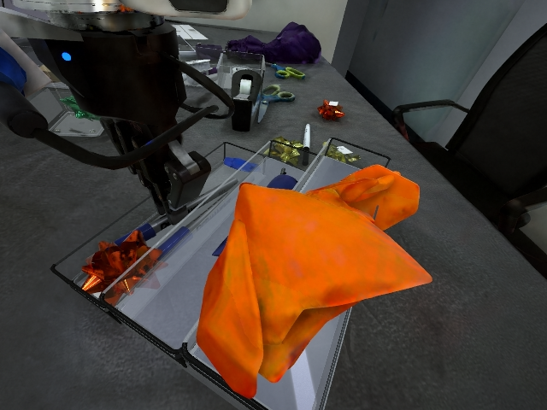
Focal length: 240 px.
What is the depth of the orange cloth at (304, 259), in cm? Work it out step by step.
Actual span ~ 8.5 cm
Edges: (255, 184), (340, 314)
Apparent span = sqrt((340 - 255)**2 + (314 - 184)**2) = 155 px
Distance from the camera = focal length * actual span / apparent span = 240 * 8.5 / 155 = 13.2 cm
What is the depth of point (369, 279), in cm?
11.2
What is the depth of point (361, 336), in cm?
22.5
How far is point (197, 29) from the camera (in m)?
0.977
